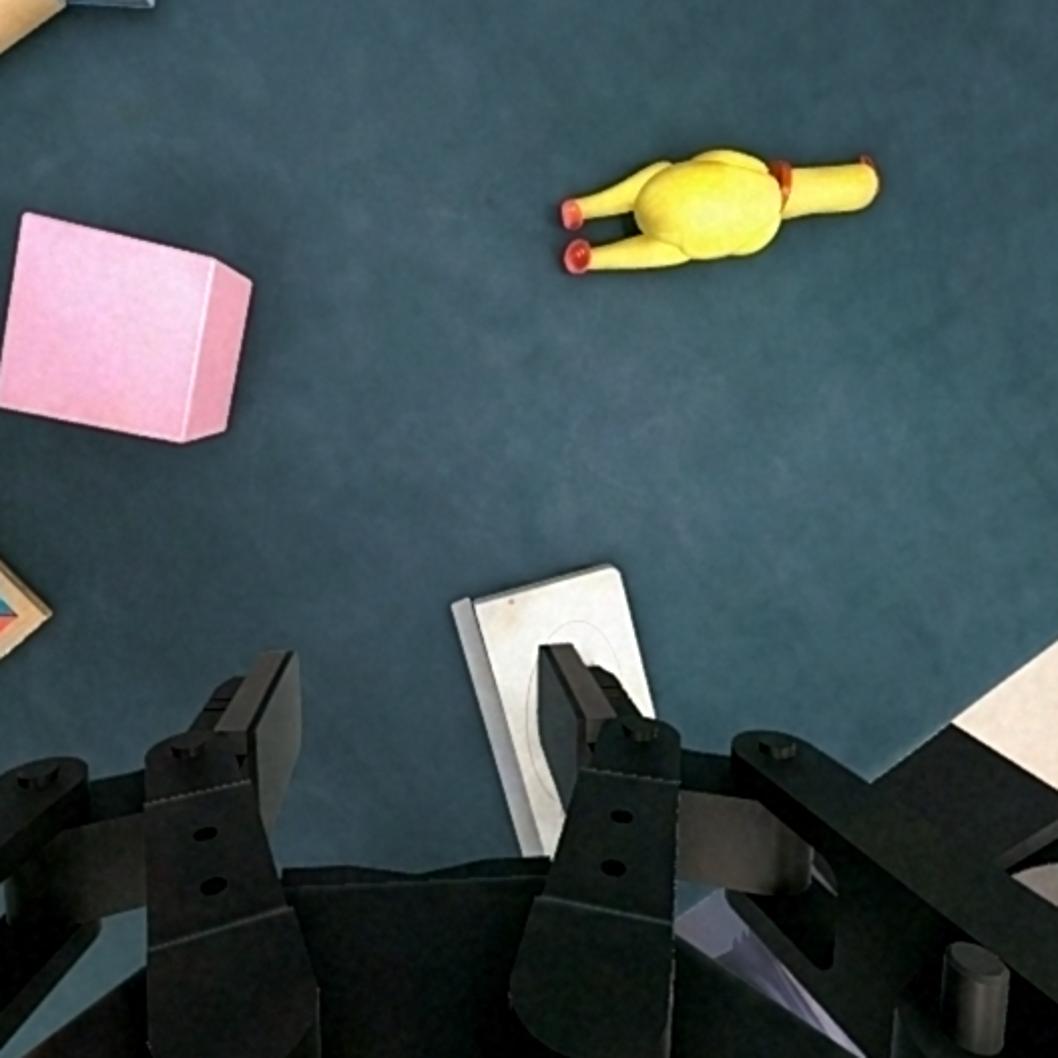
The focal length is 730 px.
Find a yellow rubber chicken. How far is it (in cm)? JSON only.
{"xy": [737, 207], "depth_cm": 31.5}
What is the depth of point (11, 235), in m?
0.33
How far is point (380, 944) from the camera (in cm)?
7.1
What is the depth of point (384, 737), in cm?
37.5
